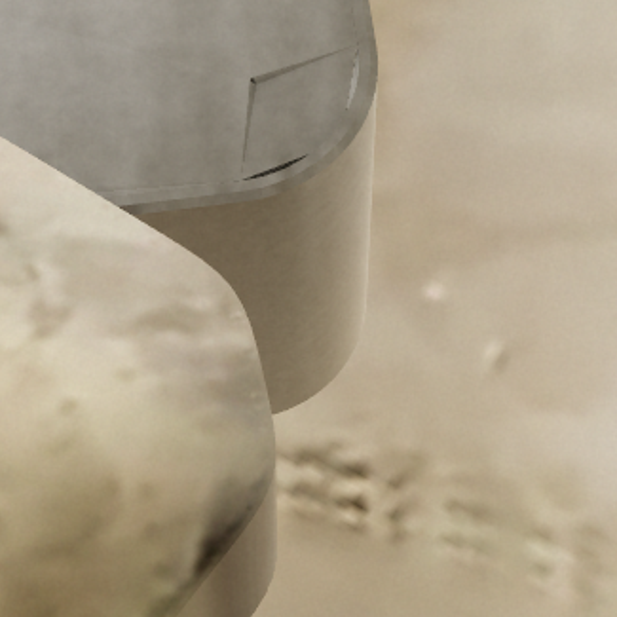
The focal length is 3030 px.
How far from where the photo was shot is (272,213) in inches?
38.55

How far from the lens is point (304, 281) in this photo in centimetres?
103.9

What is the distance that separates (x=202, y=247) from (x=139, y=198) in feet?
0.125

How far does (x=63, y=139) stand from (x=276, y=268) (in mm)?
91

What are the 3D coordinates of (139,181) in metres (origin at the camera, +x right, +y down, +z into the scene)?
(-0.054, -0.041, 0.967)

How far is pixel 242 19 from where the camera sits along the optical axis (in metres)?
0.990

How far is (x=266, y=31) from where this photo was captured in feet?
3.244

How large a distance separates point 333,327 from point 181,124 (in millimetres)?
147

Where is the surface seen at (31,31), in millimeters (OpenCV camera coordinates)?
(-90, -90, 988)

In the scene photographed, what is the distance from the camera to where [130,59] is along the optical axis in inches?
38.75

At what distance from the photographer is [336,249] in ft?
3.404

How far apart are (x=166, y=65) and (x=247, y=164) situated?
0.045 m

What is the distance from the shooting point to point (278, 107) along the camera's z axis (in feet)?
3.212

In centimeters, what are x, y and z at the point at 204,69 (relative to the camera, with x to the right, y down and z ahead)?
(-3.4, -7.7, 98.3)

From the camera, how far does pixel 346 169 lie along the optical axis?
3.245 feet

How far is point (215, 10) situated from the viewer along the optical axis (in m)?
0.992
